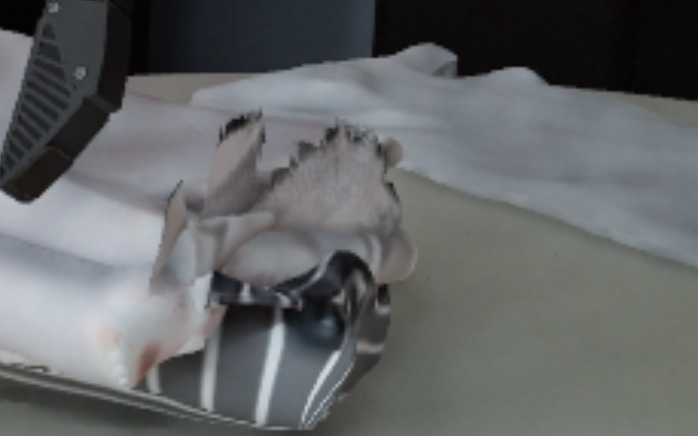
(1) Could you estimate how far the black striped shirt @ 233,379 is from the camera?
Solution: 2.08 metres
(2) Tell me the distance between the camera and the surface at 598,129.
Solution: 2.54 metres
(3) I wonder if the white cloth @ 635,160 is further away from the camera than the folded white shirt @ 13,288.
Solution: Yes
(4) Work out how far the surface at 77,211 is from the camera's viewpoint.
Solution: 2.06 metres
